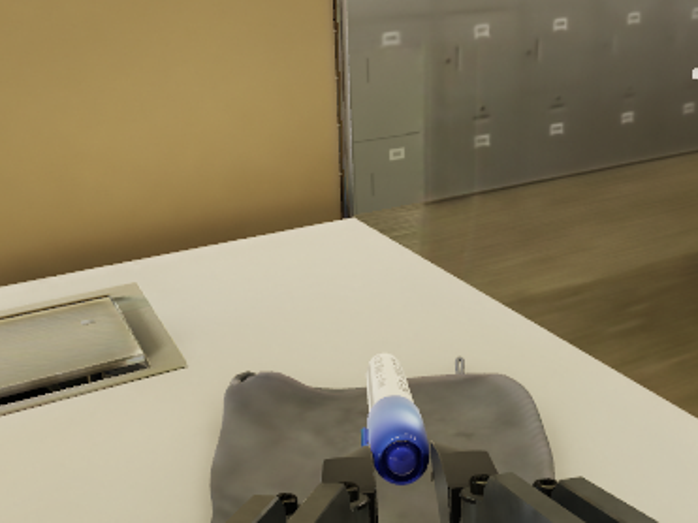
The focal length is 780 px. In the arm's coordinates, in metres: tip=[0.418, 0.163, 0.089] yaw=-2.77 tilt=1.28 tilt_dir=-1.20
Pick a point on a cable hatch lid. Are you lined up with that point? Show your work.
Cable hatch lid: pixel (0, 356)
Going straight down, the gripper lands at: (398, 457)
Error right in the image ≈ -0.214 m
Error up in the image ≈ 0.208 m
Image right, in the arm's axes = (cos(yaw), sin(yaw)) = (cos(-2.77), sin(-2.77)) = (-0.932, -0.363)
Image up, in the arm's axes = (-sin(yaw), cos(yaw)) = (0.363, -0.932)
Move = error right × image right + error up × image up = -0.214 × (-0.932, -0.363) + 0.208 × (0.363, -0.932) = (0.275, -0.116) m
Target = tip + move = (0.418, 0.163) + (0.275, -0.116) = (0.693, 0.047) m
Distance to move = √(0.275² + (-0.116)²) = 0.298 m
Lined up (within 0.02 m)? 0.298 ≥ 0.02, so no
